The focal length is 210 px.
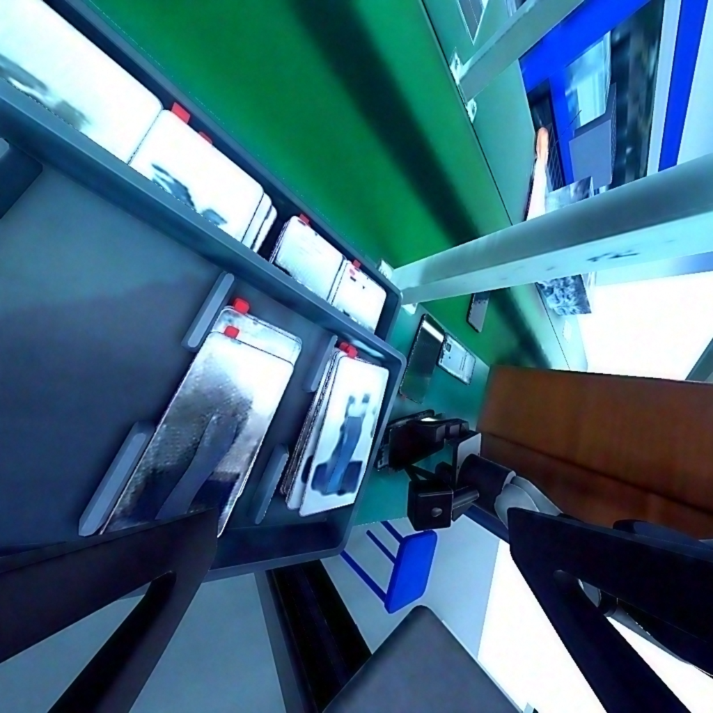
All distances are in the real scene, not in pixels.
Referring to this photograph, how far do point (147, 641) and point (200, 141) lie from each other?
0.27 meters

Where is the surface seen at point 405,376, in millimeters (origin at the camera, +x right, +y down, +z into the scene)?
(87, 35, 366)

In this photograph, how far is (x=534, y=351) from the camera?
89.1cm

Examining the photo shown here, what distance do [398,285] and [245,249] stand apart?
0.22 m

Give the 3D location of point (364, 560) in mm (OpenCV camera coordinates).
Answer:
(54, 1386, 1406)

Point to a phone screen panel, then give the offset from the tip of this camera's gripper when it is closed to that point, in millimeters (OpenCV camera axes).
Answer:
(211, 428), offset (-118, 4, 101)

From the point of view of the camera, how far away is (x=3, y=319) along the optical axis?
4.45 inches

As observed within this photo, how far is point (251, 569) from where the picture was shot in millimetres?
172

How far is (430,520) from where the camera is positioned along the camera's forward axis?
0.21 meters

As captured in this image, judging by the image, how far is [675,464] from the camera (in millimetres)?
346

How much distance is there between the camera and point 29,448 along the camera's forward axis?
121mm

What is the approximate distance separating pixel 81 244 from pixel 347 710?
1.381 ft

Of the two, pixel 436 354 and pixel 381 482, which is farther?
pixel 436 354

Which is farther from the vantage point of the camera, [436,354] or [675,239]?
[436,354]

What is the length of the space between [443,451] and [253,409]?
17.79 inches

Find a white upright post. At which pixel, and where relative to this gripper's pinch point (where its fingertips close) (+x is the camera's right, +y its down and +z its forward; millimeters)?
[588,234], offset (179, -149, 97)

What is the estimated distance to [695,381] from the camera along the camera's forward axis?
35.9 cm

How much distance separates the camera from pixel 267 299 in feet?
0.63
